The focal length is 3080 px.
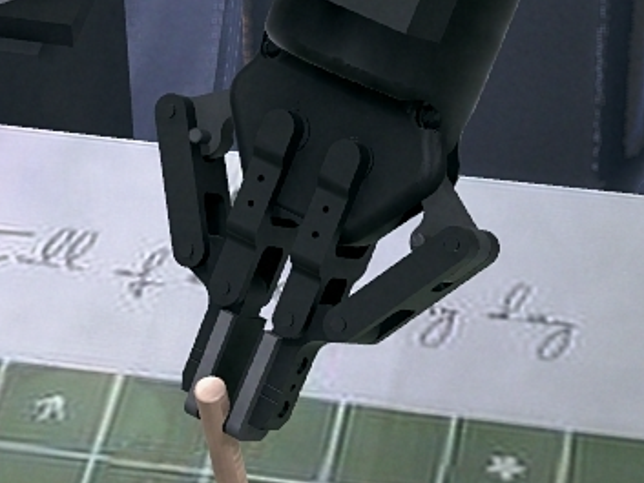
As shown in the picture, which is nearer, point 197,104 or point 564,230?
point 197,104

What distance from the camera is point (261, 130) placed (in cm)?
101.0

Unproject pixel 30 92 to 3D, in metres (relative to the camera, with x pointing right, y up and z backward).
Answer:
(-0.141, 0.072, -1.487)

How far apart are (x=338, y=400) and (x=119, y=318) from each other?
10.7cm

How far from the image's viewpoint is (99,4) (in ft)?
5.151

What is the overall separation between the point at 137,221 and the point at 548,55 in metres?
0.272

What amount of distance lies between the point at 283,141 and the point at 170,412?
30.4 cm

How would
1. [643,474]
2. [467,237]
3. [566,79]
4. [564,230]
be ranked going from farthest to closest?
[566,79]
[564,230]
[643,474]
[467,237]

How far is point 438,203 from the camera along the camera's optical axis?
39.26 inches

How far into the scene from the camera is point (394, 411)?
1.287 m

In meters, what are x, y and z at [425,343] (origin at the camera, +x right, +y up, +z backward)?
(0.044, -0.044, -1.317)

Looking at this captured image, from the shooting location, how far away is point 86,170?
1.404m

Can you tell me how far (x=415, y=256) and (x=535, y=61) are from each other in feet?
1.878

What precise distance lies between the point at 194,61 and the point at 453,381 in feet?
2.513

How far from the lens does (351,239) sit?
100.7 cm

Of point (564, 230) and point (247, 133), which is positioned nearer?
point (247, 133)

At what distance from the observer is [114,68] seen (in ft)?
5.310

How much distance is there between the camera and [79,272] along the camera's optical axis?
4.438 feet

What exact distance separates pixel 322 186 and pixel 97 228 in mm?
386

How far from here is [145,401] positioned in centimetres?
129.3

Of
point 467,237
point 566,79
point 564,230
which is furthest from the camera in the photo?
point 566,79

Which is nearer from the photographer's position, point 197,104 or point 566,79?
point 197,104

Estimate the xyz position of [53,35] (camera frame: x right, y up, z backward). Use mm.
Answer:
(-129, 99, -1472)
